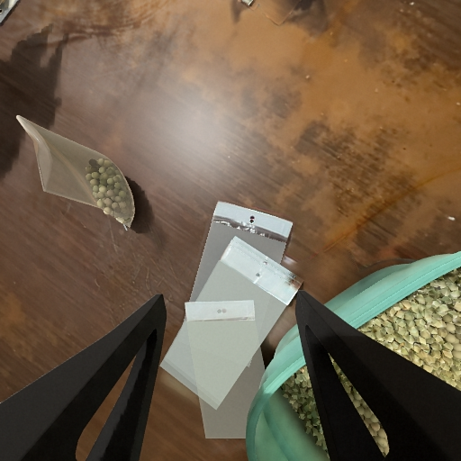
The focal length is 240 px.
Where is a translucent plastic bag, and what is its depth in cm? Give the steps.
Location: (215, 354)
Endpoints: (218, 300), (240, 438)
Apparent size = √((240 − 218)² + (438 − 300)²) = 140 px
Real size ≈ 17.0 cm
Depth = focal length × real size / apparent size = 240 × 17.0 / 140 = 29.1 cm
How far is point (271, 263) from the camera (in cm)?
26.7
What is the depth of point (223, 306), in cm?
27.0
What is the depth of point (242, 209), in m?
0.28
